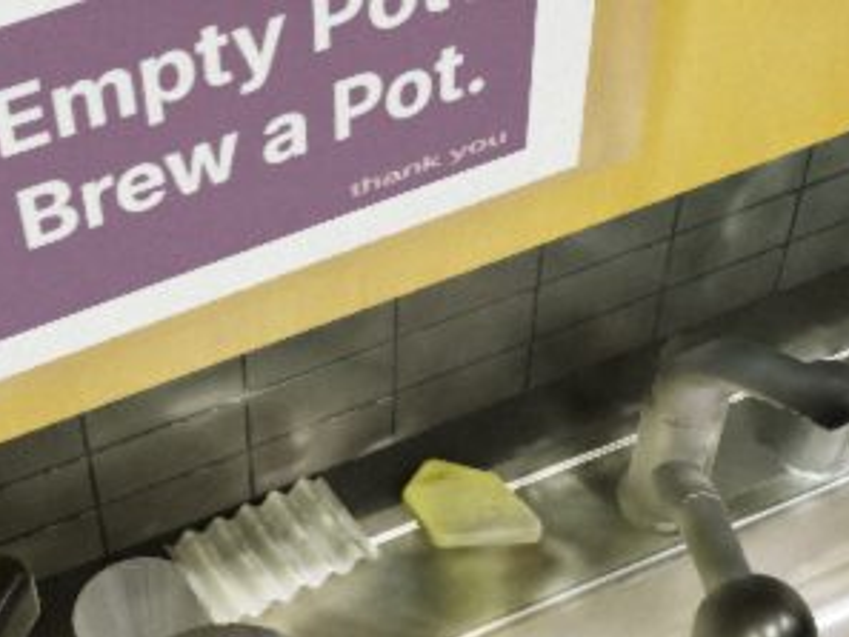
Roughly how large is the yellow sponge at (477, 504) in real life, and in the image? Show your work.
Physical span ≈ 7.2 cm
Edges: (403, 504), (523, 504)
Apparent span = 523 - 403 = 120 px
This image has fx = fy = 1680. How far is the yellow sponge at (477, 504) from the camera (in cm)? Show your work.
Depth = focal length * physical span / apparent span = 1680 * 7.2 / 120 = 100.8 cm
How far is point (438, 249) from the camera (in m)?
0.494
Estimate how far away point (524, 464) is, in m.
1.058
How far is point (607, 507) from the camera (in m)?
1.038
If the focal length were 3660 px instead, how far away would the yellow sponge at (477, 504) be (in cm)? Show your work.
Depth = focal length * physical span / apparent span = 3660 * 7.2 / 120 = 219.6 cm
